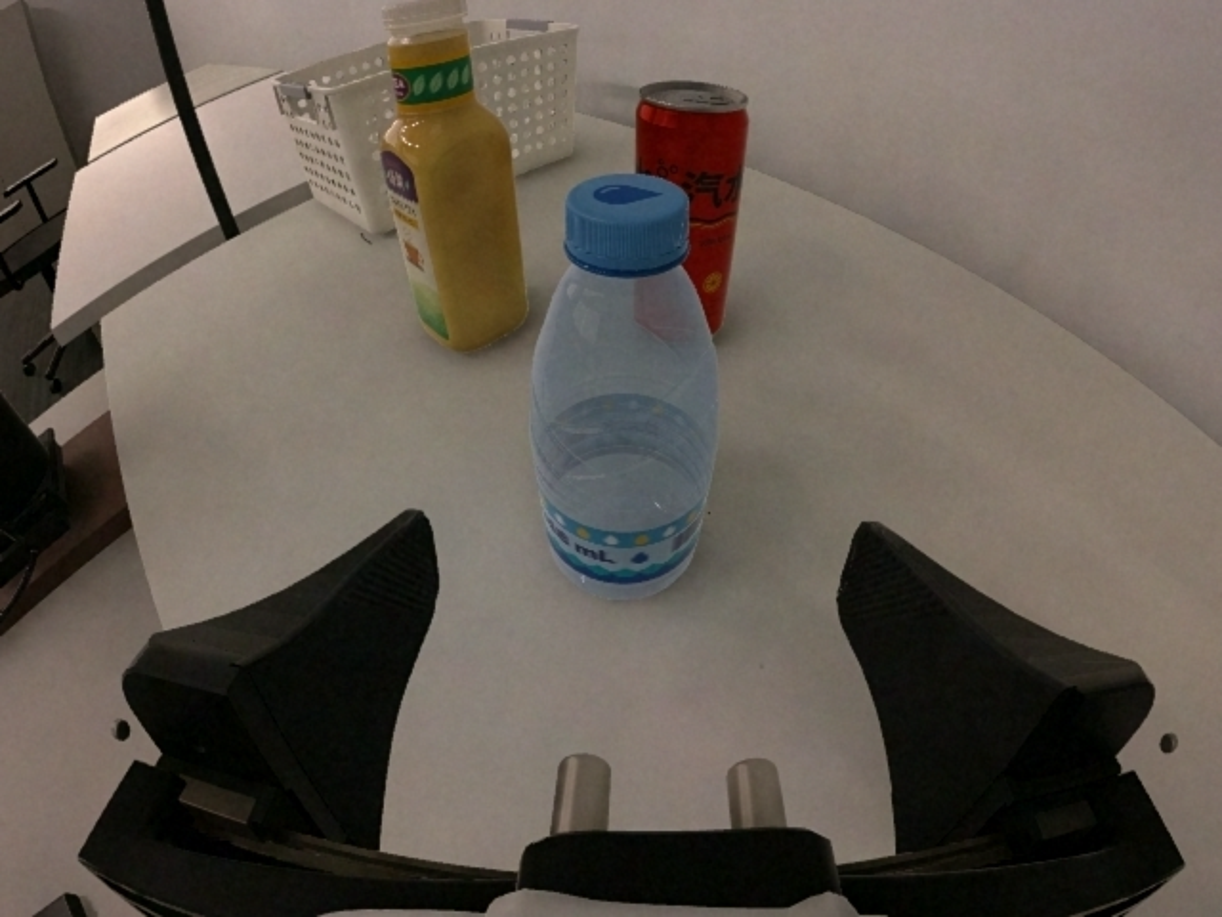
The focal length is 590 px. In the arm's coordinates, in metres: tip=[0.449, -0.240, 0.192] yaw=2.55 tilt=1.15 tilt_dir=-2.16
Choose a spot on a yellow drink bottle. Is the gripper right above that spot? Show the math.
Yellow drink bottle: pixel (442, 209)
Where the gripper would land: (629, 709)
Offset right in the picture ≈ -0.101 m
Offset up in the picture ≈ 0.201 m
Picture right, in the arm's axes = (cos(yaw), sin(yaw)) = (cos(2.55), sin(2.55)) = (-0.830, 0.558)
Picture up, in the arm's axes = (-sin(yaw), cos(yaw)) = (-0.558, -0.830)
Move = offset right × picture right + offset up × picture up = -0.101 × (-0.830, 0.558) + 0.201 × (-0.558, -0.830) = (-0.028, -0.223) m
Target = tip + move = (0.449, -0.240) + (-0.028, -0.223) = (0.421, -0.463) m
Length of the move = √((-0.028)² + (-0.223)²) = 0.225 m
Lined up (within 0.02 m)? 0.225 ≥ 0.02, so no
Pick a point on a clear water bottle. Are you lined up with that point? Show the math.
Clear water bottle: pixel (594, 390)
Where the gripper would land: (629, 709)
Offset right in the picture ≈ -0.014 m
Offset up in the picture ≈ 0.051 m
Picture right, in the arm's axes = (cos(yaw), sin(yaw)) = (cos(2.55), sin(2.55)) = (-0.830, 0.558)
Picture up, in the arm's axes = (-sin(yaw), cos(yaw)) = (-0.558, -0.830)
Move = offset right × picture right + offset up × picture up = -0.014 × (-0.830, 0.558) + 0.051 × (-0.558, -0.830) = (-0.017, -0.050) m
Target = tip + move = (0.449, -0.240) + (-0.017, -0.050) = (0.432, -0.290) m
Length of the move = √((-0.017)² + (-0.050)²) = 0.053 m
Lined up (within 0.02 m)? 0.053 ≥ 0.02, so no
